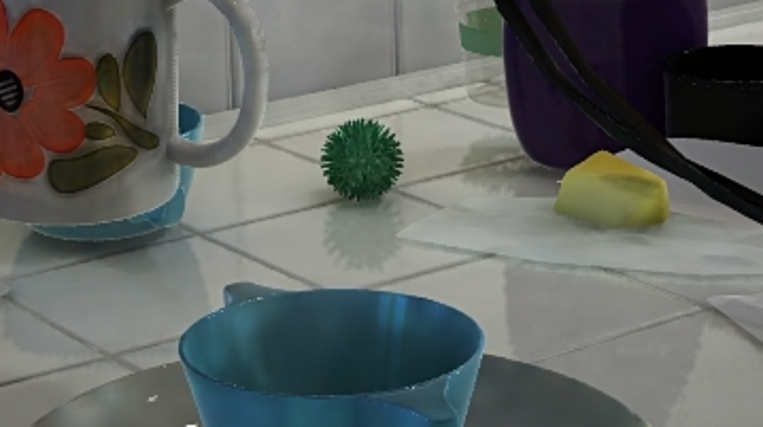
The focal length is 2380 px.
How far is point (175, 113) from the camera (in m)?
0.886
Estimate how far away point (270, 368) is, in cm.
80.1
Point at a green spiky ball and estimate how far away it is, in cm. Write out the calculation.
Location: (366, 151)
Opposite edges: (333, 131), (388, 186)
Size in pixels = sqrt((388 - 333)^2 + (186 - 131)^2) = 78 px
True size ≈ 3.8 cm
Depth = focal length * true size / size in pixels = 2380 * 3.8 / 78 = 115.9 cm
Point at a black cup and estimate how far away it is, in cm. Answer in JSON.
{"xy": [751, 96], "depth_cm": 111.0}
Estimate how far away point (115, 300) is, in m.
1.027
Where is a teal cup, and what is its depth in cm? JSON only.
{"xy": [324, 372], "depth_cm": 80.6}
